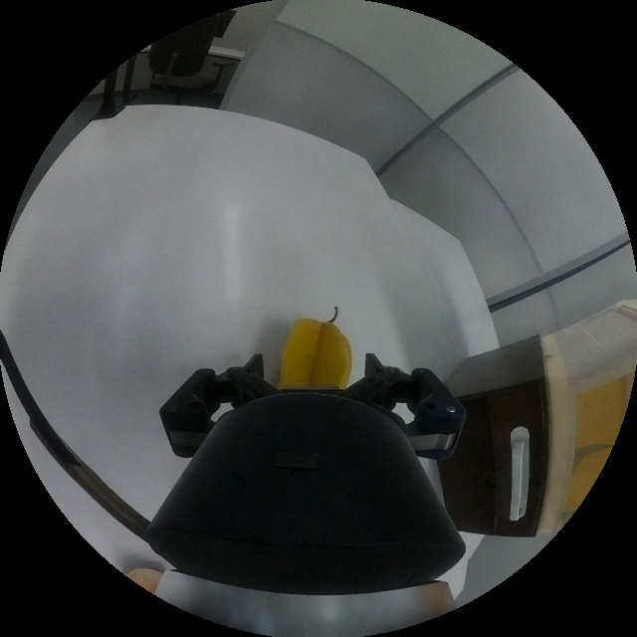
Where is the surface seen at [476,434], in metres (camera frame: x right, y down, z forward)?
(0.244, 0.180, 0.249)

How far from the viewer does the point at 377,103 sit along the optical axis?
692 mm

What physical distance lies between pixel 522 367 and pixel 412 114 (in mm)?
1285

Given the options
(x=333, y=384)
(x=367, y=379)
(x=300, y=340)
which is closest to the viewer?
(x=367, y=379)

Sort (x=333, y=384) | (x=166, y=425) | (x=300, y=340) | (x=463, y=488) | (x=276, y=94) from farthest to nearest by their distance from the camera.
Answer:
1. (x=276, y=94)
2. (x=463, y=488)
3. (x=300, y=340)
4. (x=333, y=384)
5. (x=166, y=425)

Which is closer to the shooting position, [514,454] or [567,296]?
[514,454]

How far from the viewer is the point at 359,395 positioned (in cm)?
9.5

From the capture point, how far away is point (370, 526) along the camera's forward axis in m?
0.020

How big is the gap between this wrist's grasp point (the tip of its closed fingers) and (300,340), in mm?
22

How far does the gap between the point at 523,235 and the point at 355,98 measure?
98.5cm

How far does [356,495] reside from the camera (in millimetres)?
25

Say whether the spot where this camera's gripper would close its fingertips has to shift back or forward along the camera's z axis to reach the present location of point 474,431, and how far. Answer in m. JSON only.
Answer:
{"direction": "forward", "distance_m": 0.060}

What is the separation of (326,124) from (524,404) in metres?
1.277

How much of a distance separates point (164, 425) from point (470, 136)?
4.716 ft

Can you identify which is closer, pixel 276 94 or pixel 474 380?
pixel 474 380

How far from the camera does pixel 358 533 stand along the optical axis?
1.8cm

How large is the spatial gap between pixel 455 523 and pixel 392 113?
5.160 feet

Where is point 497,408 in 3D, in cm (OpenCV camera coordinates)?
(25.4, 12.8, 22.4)

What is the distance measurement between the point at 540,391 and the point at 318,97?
4.063 ft

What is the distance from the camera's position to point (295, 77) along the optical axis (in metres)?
0.531

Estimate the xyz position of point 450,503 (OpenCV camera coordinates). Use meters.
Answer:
(0.261, 0.366, 0.274)

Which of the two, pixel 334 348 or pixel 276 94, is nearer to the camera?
pixel 334 348

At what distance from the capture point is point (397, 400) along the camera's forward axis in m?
0.128

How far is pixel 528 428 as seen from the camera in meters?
0.181

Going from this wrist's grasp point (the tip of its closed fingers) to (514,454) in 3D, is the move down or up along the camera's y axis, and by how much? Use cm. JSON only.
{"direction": "down", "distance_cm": 14.5}

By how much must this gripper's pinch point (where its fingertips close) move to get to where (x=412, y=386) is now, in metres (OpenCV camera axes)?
(0.062, 0.005, -0.069)

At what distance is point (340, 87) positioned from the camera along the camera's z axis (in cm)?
60.4
